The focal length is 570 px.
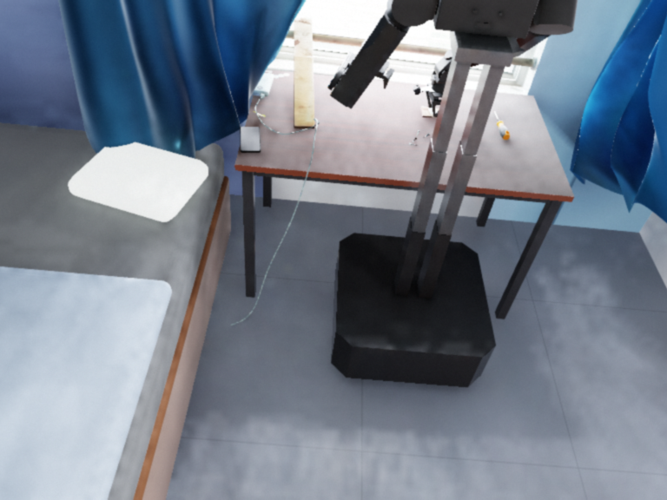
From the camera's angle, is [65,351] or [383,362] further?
[383,362]

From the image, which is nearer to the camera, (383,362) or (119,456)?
(119,456)

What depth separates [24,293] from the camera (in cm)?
162.7

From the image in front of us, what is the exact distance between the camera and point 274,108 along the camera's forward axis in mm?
2245

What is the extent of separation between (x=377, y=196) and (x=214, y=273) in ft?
3.318

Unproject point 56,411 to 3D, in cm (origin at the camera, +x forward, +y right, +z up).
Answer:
(138.9, -67.6, -39.4)

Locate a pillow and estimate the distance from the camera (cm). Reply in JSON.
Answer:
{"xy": [148, 171], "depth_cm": 203.4}

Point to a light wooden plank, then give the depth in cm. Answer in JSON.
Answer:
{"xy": [307, 67], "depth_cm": 227.6}

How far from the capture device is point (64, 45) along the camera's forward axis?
2.430 metres

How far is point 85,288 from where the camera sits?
166.0cm

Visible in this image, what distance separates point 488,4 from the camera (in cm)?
153.3

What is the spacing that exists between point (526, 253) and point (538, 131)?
0.501 metres

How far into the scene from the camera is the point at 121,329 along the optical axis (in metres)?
1.571

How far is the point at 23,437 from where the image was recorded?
1335mm

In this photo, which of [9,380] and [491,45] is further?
[491,45]

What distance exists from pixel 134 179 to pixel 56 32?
2.959 feet

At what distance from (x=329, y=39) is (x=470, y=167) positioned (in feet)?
3.138

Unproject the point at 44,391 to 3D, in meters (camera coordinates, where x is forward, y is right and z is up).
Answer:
(1.423, -0.723, -0.354)

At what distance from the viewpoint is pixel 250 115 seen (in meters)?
2.192
